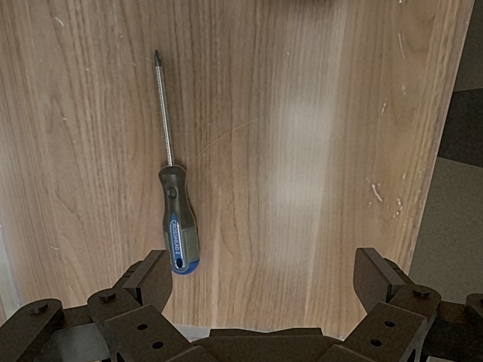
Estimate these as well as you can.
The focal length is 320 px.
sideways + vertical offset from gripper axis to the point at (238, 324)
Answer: 1.0 in to the left and 6.7 in down
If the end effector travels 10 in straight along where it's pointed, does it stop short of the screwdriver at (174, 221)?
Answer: No
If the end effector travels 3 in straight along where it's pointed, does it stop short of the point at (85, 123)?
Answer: Yes
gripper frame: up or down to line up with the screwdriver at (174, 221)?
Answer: Down
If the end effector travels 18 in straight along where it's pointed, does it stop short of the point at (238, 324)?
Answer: No
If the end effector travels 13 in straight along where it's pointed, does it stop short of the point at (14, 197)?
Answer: No
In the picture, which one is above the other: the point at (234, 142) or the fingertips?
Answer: The point at (234, 142)
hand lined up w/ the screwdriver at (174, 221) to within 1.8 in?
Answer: No
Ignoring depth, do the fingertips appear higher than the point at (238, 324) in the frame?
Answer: Yes
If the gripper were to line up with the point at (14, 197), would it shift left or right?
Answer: Left
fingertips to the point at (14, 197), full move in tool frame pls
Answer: 10.3 in to the left, 0.6 in down and 7.6 in forward
